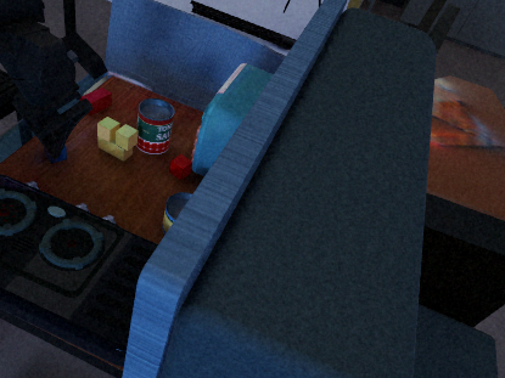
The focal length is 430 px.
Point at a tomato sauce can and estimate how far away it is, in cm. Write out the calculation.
Pixel: (158, 137)
Edges: (151, 154), (158, 98)
Size in the image = sqrt((158 - 151)^2 + (154 - 98)^2) = 56 px
True size ≈ 10.5 cm
Depth = focal length * true size / size in the image = 430 * 10.5 / 56 = 80.6 cm
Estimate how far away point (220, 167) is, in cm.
34.8
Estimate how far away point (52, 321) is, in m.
0.529
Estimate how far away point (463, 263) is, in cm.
103.2
